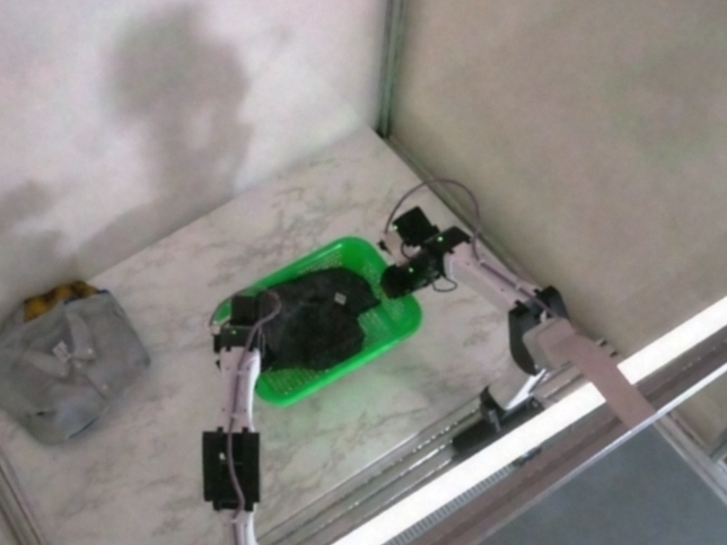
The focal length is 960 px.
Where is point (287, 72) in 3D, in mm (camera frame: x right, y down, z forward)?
(-163, -423, 2026)

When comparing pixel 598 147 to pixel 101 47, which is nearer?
pixel 101 47

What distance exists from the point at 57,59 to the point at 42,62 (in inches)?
1.08

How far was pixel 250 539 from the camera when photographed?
1.564 metres

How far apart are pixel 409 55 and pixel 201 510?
109.1 cm

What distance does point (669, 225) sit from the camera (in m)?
1.764

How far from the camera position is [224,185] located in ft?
7.152

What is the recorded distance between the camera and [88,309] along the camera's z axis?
1936mm

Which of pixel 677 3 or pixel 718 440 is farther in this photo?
pixel 718 440

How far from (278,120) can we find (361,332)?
520 millimetres

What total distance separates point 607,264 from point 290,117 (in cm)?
74.2

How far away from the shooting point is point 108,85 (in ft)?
5.612

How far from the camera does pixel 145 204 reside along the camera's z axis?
6.696ft

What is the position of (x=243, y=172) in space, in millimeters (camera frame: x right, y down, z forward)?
(-278, -232, 2189)

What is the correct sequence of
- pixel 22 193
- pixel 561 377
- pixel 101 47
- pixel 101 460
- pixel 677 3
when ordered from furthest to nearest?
pixel 561 377 → pixel 101 460 → pixel 22 193 → pixel 101 47 → pixel 677 3

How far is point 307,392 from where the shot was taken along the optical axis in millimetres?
1835

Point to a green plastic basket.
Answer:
(355, 249)

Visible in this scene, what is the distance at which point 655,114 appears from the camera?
165.2cm
